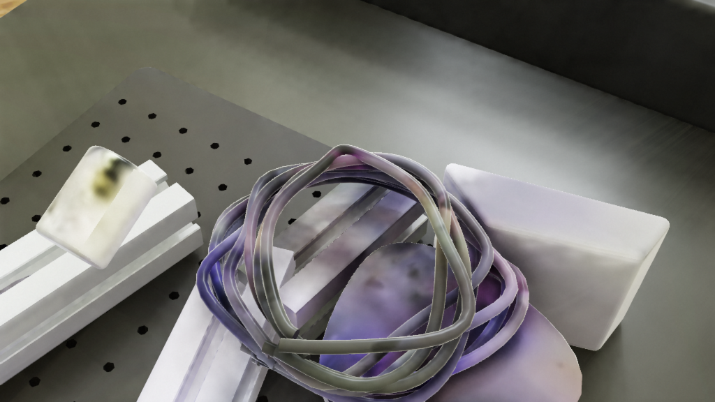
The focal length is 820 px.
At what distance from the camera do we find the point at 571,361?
36.4 cm

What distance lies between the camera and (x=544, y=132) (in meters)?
0.55

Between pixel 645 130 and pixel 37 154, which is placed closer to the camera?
pixel 37 154

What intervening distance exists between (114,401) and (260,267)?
11.4 centimetres

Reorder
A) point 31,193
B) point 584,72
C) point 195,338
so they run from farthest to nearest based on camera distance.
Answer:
point 584,72 → point 31,193 → point 195,338

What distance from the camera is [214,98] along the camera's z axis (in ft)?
1.78

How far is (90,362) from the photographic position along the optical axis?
41.1 cm

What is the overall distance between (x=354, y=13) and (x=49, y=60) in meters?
0.23

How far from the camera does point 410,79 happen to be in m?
0.58

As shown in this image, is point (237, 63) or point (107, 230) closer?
point (107, 230)

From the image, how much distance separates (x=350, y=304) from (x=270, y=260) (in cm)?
5.2

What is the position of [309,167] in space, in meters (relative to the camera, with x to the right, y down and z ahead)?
(-0.023, -0.016, 0.387)

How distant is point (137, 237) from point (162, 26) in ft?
0.84

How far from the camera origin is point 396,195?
432 mm

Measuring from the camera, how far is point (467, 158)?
1.733 feet

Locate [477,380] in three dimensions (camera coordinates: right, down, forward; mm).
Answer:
(53, 78, 356)

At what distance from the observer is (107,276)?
409 millimetres
